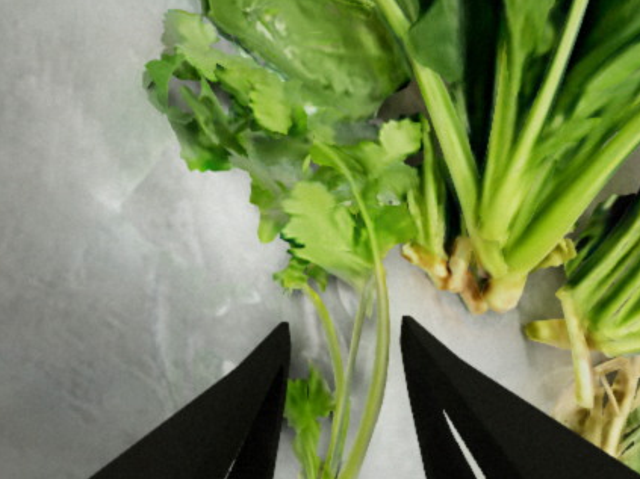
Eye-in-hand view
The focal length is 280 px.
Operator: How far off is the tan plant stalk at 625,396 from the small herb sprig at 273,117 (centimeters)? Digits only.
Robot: 22.4
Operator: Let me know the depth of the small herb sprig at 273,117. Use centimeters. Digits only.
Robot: 9.9
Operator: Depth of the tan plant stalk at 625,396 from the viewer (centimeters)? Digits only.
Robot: 14.4
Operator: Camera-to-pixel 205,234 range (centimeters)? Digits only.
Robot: 12.0
